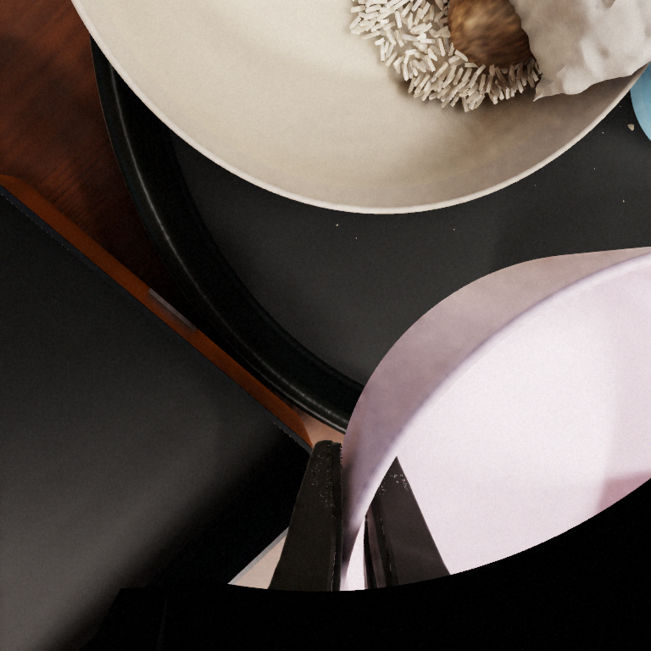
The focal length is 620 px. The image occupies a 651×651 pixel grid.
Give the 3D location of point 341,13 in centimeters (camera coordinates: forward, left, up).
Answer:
(22.2, -0.6, 11.2)

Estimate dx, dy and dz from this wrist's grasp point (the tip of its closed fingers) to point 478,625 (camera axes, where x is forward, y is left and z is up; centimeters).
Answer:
(-10.1, 0.1, 1.8)

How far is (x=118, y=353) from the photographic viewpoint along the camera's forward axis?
0.265 metres

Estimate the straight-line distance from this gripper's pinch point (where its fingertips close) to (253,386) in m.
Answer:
0.138

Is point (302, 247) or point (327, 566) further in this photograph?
point (302, 247)

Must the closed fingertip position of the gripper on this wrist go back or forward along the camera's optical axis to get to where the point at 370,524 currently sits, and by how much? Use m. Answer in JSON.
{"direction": "back", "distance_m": 0.021}

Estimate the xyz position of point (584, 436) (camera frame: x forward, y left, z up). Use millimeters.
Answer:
(152, -64, -28)

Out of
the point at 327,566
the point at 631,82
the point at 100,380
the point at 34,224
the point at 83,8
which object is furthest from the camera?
the point at 100,380

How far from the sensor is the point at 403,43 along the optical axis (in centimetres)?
22.4

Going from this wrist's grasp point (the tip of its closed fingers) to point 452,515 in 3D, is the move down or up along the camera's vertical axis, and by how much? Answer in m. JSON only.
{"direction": "down", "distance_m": 0.021}

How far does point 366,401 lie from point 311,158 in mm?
129

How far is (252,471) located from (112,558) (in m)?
0.081

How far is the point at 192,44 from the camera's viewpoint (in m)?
0.214

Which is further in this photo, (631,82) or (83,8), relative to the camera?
(631,82)

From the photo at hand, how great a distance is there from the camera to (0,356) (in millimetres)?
262

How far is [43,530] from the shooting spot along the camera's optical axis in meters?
0.287

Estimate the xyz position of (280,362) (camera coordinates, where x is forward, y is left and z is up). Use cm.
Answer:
(25.5, 1.8, -1.5)

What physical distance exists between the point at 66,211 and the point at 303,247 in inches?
3.82

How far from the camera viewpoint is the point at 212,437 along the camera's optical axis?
0.279 metres

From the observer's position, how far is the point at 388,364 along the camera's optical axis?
121 millimetres

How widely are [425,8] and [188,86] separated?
87 millimetres

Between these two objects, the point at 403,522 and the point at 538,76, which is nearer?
the point at 403,522

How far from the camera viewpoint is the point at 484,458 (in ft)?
0.487

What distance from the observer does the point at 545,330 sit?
5.55 inches

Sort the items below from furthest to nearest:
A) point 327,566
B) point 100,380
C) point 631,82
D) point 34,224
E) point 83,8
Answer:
point 100,380, point 34,224, point 631,82, point 83,8, point 327,566

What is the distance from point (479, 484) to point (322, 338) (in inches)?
5.03
